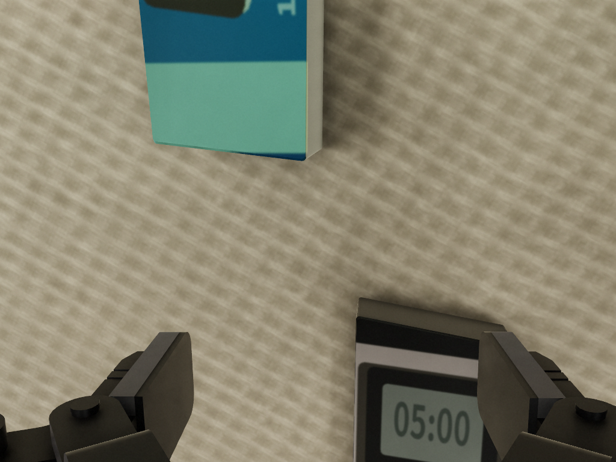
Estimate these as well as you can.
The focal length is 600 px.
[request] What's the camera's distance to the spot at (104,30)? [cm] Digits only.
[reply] 21.5
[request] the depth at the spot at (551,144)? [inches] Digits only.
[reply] 8.1
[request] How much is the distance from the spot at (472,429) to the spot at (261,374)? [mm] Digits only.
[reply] 81
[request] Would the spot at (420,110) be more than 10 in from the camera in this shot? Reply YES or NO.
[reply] NO
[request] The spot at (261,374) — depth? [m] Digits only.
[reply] 0.235
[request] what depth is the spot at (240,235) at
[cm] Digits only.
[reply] 22.4
